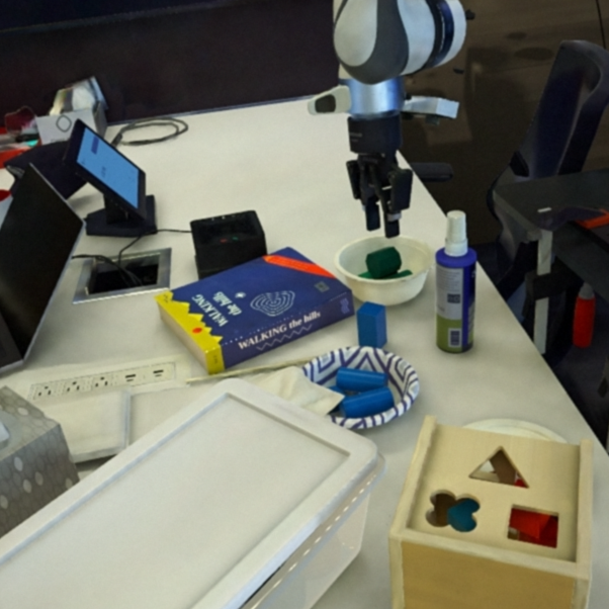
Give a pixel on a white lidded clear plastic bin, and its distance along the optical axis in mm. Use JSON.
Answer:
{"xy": [327, 554], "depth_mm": 625}

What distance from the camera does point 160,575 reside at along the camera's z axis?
1.802 ft

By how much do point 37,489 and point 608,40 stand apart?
2.482 meters

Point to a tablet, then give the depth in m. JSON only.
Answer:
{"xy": [94, 154], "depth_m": 1.360}

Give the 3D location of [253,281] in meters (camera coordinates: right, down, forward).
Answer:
(-0.078, -0.035, 1.087)

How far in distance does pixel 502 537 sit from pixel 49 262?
0.764 metres

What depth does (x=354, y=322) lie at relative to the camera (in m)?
1.045

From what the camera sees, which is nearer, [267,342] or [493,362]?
[493,362]

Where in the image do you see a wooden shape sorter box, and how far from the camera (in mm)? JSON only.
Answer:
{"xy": [481, 605], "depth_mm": 538}

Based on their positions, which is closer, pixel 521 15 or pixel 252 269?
pixel 252 269

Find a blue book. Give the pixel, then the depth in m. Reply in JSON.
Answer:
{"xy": [258, 303], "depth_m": 1.032}

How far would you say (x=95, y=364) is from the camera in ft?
3.333

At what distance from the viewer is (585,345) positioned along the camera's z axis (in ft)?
3.216

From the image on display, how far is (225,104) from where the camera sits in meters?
2.095

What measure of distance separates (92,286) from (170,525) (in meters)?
0.724

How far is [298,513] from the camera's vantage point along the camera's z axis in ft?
1.907

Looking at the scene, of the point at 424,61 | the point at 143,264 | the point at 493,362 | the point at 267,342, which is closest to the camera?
the point at 424,61

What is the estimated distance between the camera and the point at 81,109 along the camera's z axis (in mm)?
1939

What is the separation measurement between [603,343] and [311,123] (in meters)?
1.117

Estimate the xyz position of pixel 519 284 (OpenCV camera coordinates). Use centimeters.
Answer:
(35.8, -3.3, 119.2)

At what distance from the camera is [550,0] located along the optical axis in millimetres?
2386
